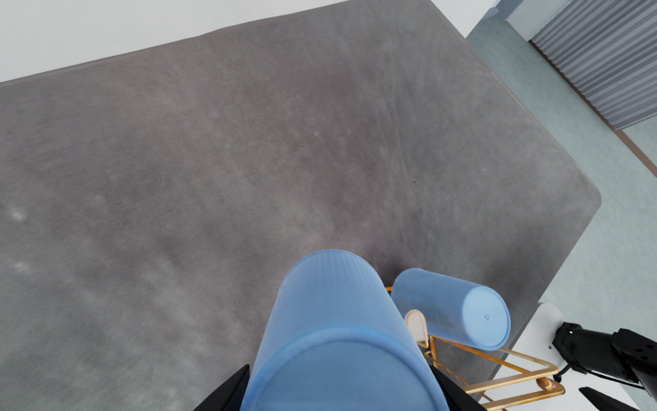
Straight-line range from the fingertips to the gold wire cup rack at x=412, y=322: 140 mm.
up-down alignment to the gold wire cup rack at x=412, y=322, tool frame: Down: 49 mm.
